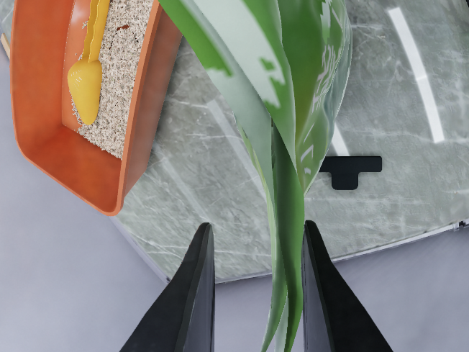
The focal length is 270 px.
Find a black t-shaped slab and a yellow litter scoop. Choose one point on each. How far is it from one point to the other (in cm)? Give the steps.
Black t-shaped slab: at (351, 167), depth ≈ 34.6 cm
Yellow litter scoop: at (85, 71), depth ≈ 31.5 cm
Gap across the image ≈ 40.3 cm
Depth gap = 34.6 - 31.5 = 3.1 cm
Total distance = √(gap across the image² + depth gap²) = √(40.3² + 3.1²) = 40.4 cm
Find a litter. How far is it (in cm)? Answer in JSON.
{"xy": [117, 10], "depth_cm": 28.2}
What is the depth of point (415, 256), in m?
0.417
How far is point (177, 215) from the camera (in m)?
0.490
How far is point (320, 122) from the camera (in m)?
0.166
